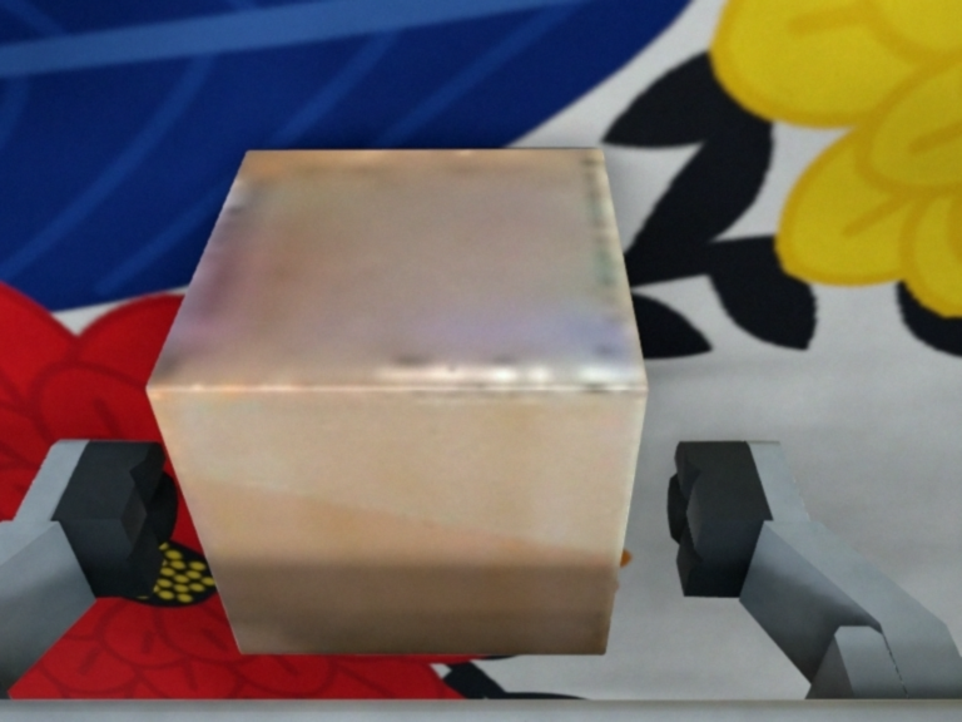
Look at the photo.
The wooden cube measures six centimetres across.
In this image, the depth of the wooden cube is roughly ten centimetres.
